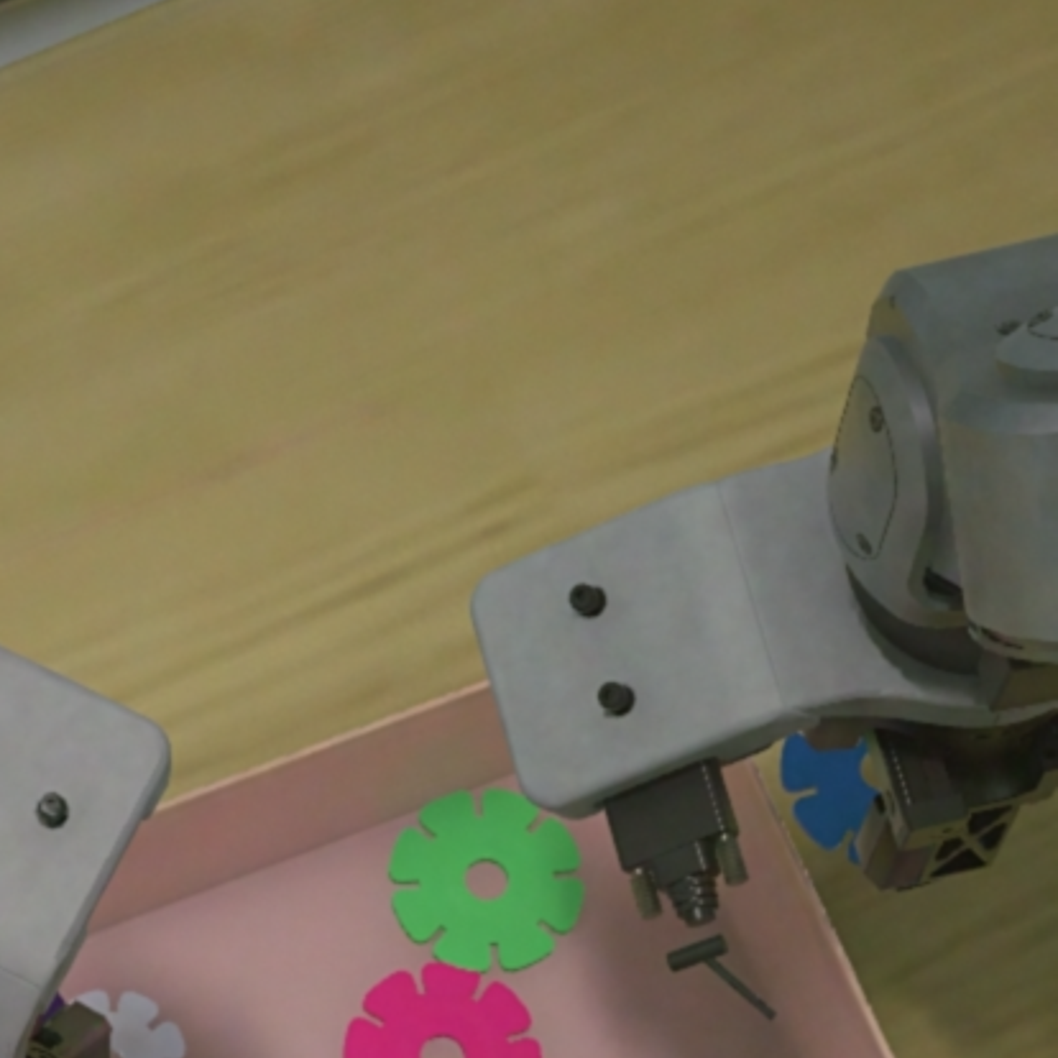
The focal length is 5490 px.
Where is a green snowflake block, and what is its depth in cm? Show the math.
Pixel: (458, 824)
Edge pixels: (391, 881), (580, 881)
Size in pixels = 580 - 391 = 189 px
True size: about 4.0 cm
Depth = focal length * true size / size in pixels = 5490 * 4.0 / 189 = 116.2 cm
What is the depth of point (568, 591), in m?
1.026
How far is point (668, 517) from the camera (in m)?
1.018
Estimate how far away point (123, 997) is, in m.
1.166
